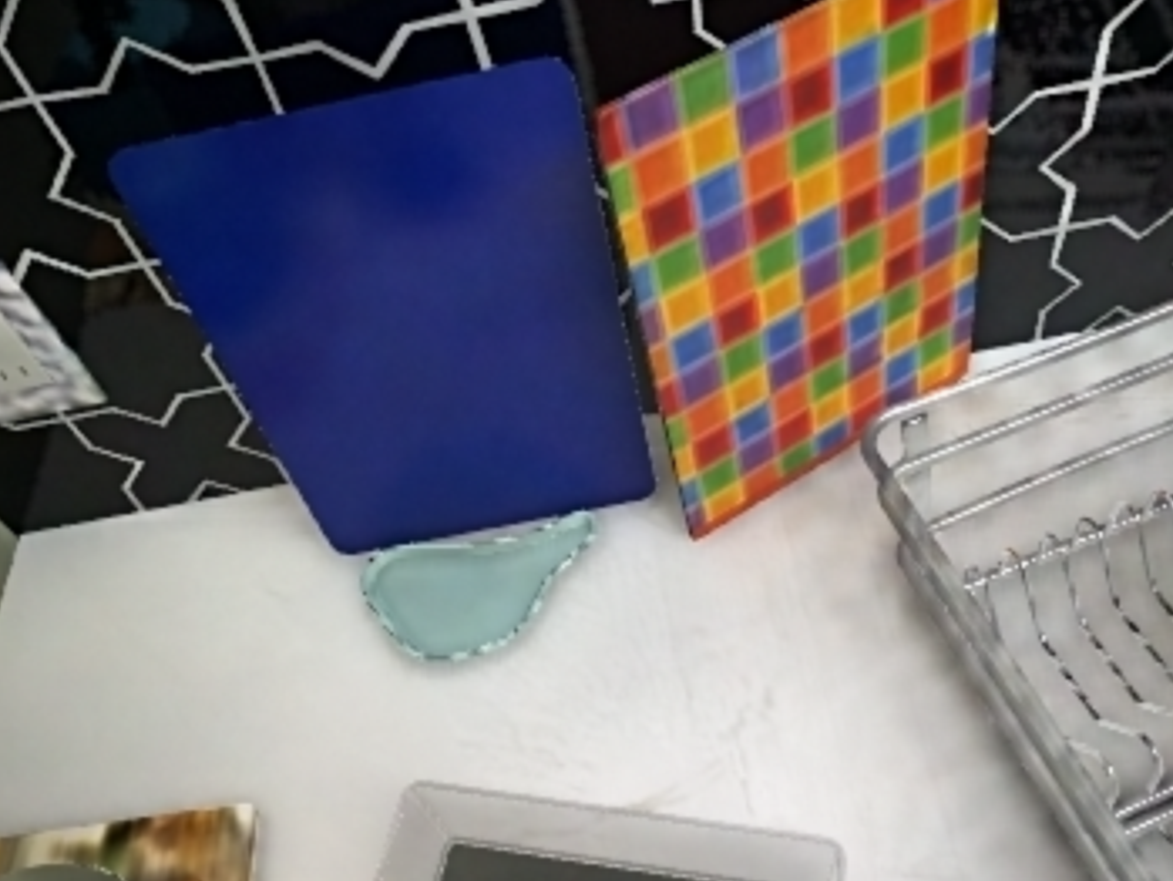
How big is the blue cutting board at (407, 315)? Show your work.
Physical span ~ 22.4 cm
Edge pixels: (215, 356), (614, 273)
Span in pixels = sqrt((614 - 215)**2 + (356 - 273)**2) = 408 px
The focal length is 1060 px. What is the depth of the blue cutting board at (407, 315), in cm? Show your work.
Depth = focal length * physical span / span in pixels = 1060 * 22.4 / 408 = 58.2 cm
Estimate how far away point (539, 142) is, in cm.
51.3
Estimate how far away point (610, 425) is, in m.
0.654
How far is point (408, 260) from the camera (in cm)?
55.1
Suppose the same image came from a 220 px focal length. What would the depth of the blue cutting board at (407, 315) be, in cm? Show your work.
Depth = focal length * physical span / span in pixels = 220 * 22.4 / 408 = 12.1 cm
